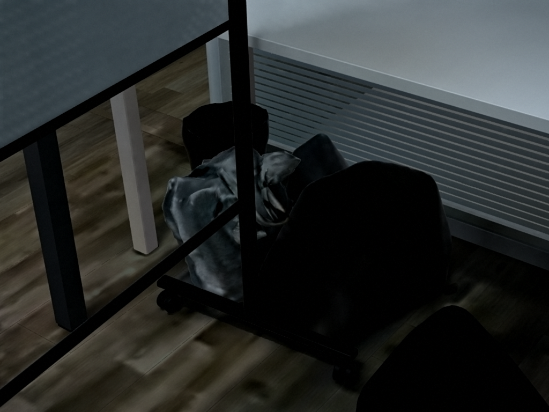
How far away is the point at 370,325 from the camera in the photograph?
244.0 centimetres

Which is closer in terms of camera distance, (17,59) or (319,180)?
(17,59)

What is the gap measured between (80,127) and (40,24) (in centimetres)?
186.2

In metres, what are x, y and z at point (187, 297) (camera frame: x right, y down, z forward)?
(-0.215, 0.226, 2.508)

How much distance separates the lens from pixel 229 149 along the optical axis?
2572 mm

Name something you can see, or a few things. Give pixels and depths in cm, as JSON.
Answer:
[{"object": "whiteboard", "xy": [45, 75], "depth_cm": 160.5}]

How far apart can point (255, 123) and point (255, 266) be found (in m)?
0.692

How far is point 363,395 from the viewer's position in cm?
212.3

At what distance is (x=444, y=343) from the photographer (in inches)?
81.36

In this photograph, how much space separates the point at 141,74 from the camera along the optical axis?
5.919 ft

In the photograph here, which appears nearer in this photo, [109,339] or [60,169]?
[60,169]

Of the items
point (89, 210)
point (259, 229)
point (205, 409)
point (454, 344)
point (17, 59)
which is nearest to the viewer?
point (17, 59)

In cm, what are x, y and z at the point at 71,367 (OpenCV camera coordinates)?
(-48.0, 38.1, 239.5)

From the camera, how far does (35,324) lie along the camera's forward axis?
2533mm

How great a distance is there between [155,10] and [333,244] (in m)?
0.825

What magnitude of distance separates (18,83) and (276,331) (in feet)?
3.395

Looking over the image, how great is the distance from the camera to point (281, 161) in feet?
8.324

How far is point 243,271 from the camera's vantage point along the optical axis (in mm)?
2358
